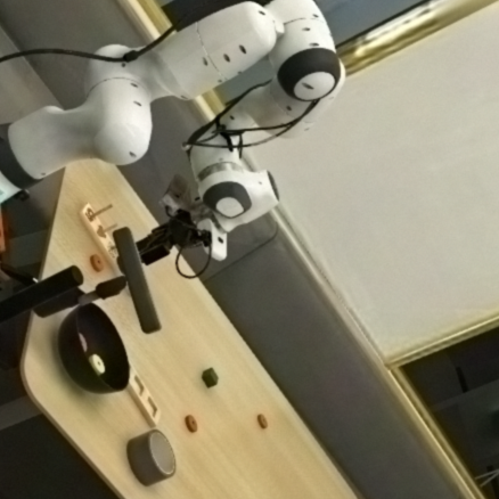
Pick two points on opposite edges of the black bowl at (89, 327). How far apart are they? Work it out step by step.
Real size ≈ 15.8 cm
Opposite edges: (71, 311), (112, 392)
Size in the image = √((112 - 71)² + (392 - 311)²) = 91 px
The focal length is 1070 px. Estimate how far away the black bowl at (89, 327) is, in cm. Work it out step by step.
Distance = focal length × real size / size in the image = 1070 × 15.8 / 91 = 185.8 cm
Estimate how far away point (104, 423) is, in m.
1.911
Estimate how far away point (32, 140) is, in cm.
184.4
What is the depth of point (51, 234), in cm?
206.7
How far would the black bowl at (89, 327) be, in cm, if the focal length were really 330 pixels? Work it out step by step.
Distance = focal length × real size / size in the image = 330 × 15.8 / 91 = 57.3 cm
